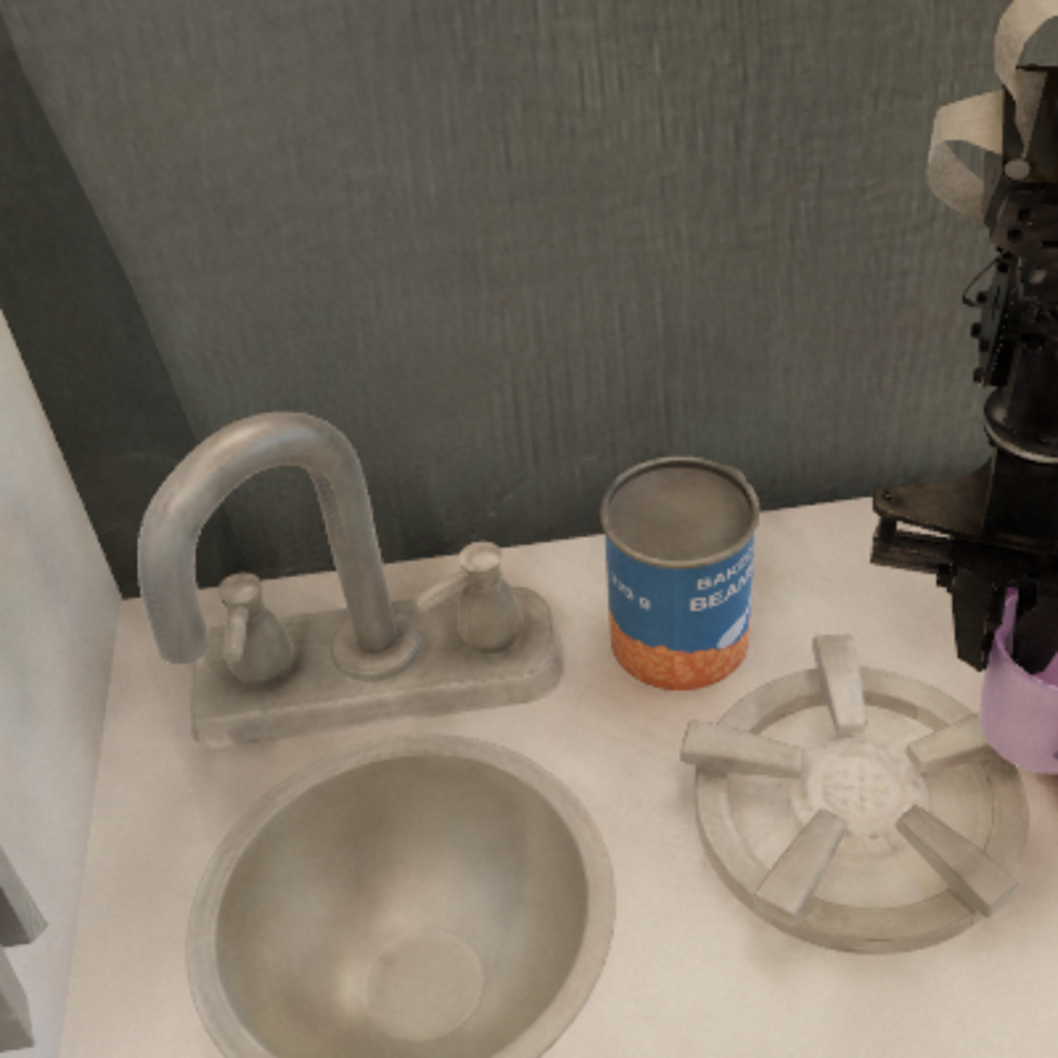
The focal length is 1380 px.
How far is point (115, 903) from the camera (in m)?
0.531
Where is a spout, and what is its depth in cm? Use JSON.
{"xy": [175, 503], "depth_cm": 46.6}
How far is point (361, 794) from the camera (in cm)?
57.9
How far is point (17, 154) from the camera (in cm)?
53.7
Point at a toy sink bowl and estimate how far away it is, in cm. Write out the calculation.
Pixel: (350, 921)
Edges: (195, 895), (616, 895)
Size in pixels = 616 − 195 = 421 px
Actual size ≈ 16.2 cm
Depth = focal length × actual size / size in pixels = 1380 × 16.2 / 421 = 53.1 cm
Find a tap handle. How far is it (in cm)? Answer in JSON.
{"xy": [265, 659], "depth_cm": 57.7}
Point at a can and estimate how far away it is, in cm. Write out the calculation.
Pixel: (673, 519)
Edges: (679, 458), (679, 690)
Size in pixels = 690 − 458 = 232 px
Actual size ≈ 10.0 cm
Depth = focal length × actual size / size in pixels = 1380 × 10.0 / 232 = 59.5 cm
